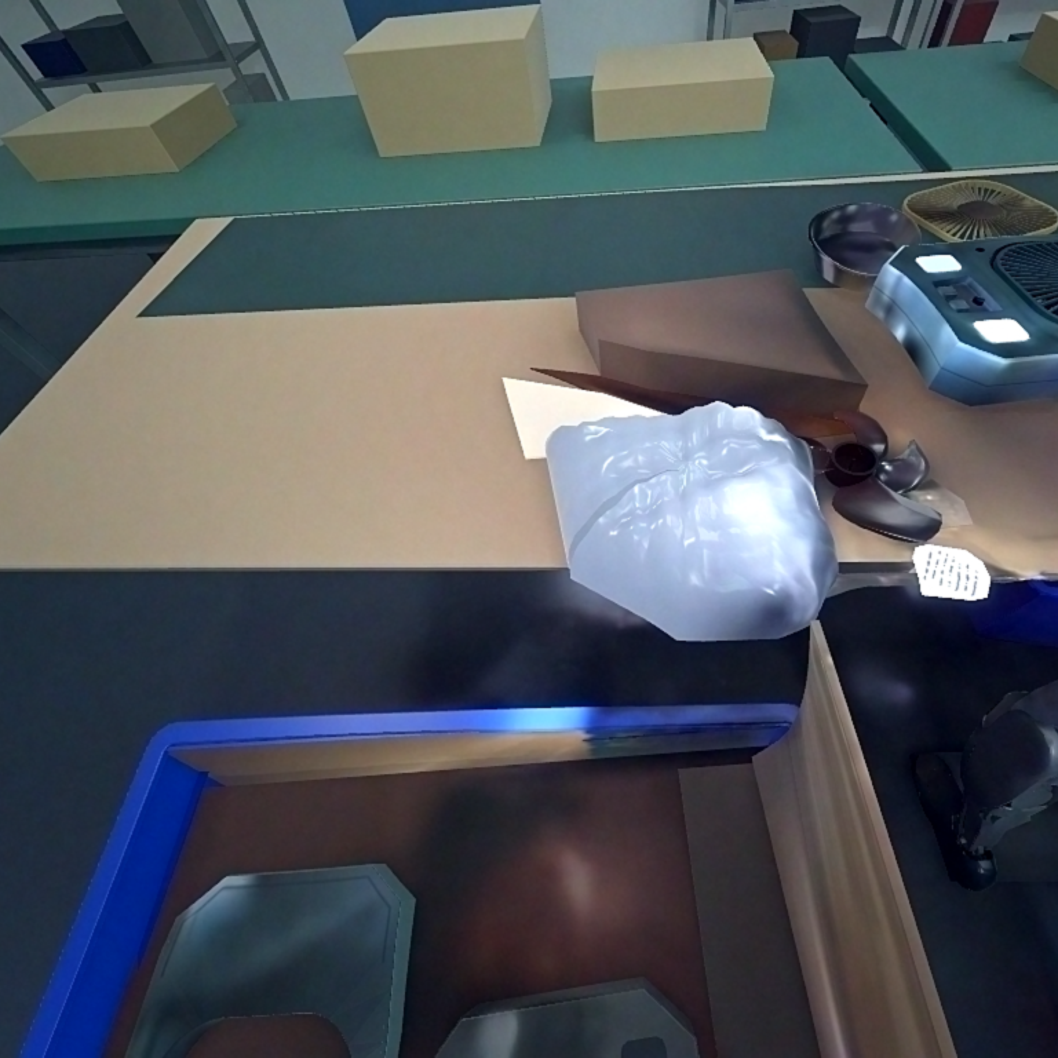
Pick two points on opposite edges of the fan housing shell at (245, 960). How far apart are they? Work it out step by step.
Physical size ≈ 21.1 cm
Endpoints: (157, 960), (407, 960)
Size in pixels = 407 − 157 = 250 px
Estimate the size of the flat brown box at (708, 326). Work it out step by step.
Physical size ≈ 25.8 cm
Endpoints: (575, 304), (843, 350)
Size in pixels = √((843 − 575)² + (350 − 304)²) = 272 px
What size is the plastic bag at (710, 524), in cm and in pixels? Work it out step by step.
Physical size ≈ 18.6 cm
Endpoints: (565, 545), (819, 509)
Size in pixels = √((819 − 565)² + (545 − 509)²) = 257 px
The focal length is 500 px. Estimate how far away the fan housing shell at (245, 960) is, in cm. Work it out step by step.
Distance = focal length × physical size ÷ size in pixels = 500 × 21.1 ÷ 250 = 42.2 cm
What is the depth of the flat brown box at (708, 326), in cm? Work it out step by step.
Distance = focal length × physical size ÷ size in pixels = 500 × 25.8 ÷ 272 = 47.4 cm
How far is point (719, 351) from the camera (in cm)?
44.8
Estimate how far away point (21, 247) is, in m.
0.923
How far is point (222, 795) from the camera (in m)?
0.513
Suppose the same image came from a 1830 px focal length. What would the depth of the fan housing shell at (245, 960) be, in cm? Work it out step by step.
Distance = focal length × physical size ÷ size in pixels = 1830 × 21.1 ÷ 250 = 154.5 cm
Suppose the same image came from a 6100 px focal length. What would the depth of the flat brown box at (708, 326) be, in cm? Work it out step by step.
Distance = focal length × physical size ÷ size in pixels = 6100 × 25.8 ÷ 272 = 578.6 cm
